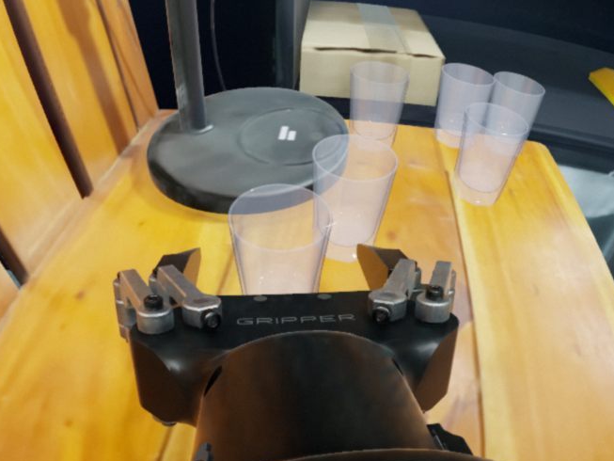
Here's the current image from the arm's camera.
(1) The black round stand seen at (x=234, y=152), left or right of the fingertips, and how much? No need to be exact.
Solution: 1 inch to the left or so.
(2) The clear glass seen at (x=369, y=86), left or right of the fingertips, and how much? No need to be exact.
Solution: 3 inches to the right or so.
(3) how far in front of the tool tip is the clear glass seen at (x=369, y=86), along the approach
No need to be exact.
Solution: 5 inches ahead.
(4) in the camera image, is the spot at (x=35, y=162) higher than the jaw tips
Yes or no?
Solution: Yes.
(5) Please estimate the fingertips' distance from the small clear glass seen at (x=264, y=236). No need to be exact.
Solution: roughly 1 inch
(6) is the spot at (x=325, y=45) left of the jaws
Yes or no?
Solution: no
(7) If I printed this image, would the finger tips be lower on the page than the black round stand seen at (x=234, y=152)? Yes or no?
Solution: Yes.
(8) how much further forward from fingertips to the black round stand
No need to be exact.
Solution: 5 inches along the approach axis.
